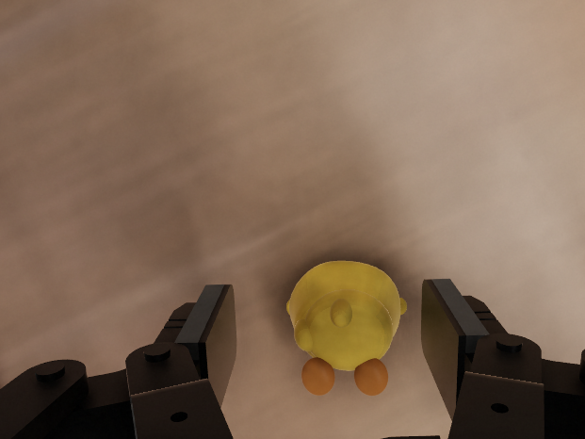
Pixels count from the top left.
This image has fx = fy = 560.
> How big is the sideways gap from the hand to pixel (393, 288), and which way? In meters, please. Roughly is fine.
0.02 m right
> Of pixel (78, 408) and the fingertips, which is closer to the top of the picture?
the fingertips
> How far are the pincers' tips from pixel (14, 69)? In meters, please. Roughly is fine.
about 0.13 m
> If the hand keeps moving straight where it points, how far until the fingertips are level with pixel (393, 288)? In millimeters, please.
about 17 mm
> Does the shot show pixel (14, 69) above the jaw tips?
yes
